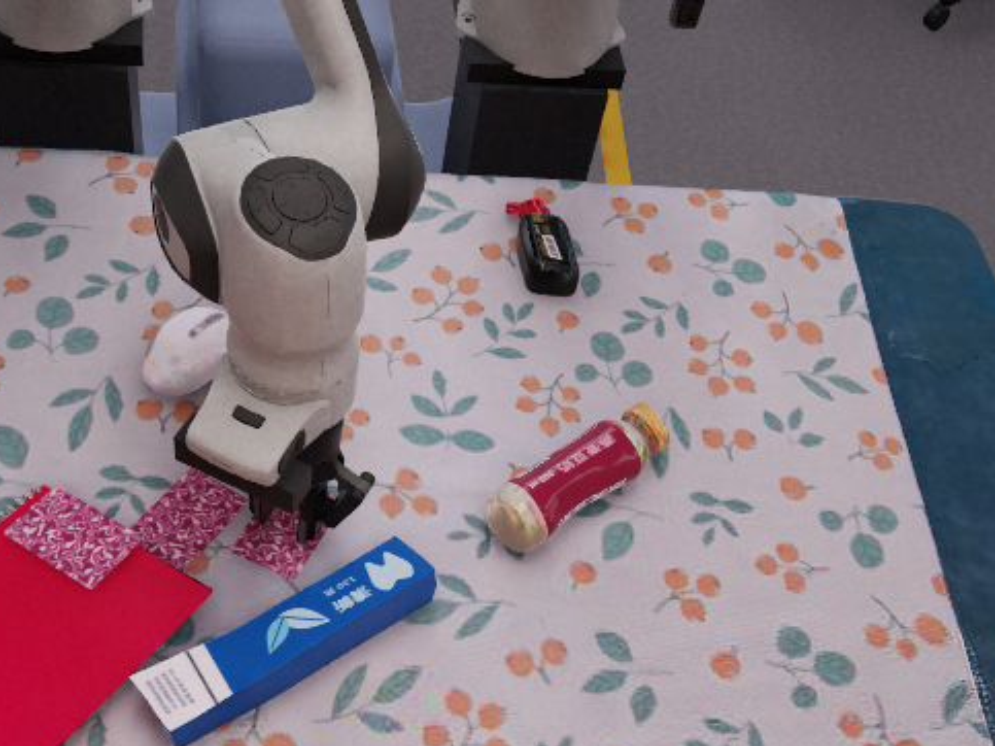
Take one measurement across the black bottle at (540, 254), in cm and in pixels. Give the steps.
Physical size ≈ 5.4 cm
Edge pixels: (517, 254), (574, 254)
Size in the image = 574 - 517 = 57 px
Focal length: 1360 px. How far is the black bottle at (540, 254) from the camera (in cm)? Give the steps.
Distance from the camera = focal length * physical size / size in the image = 1360 * 5.4 / 57 = 128.8 cm
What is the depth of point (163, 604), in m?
1.001
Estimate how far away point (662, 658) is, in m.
1.074
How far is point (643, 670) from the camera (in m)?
1.065
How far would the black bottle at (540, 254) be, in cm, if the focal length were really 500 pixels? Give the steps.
Distance from the camera = focal length * physical size / size in the image = 500 * 5.4 / 57 = 47.4 cm
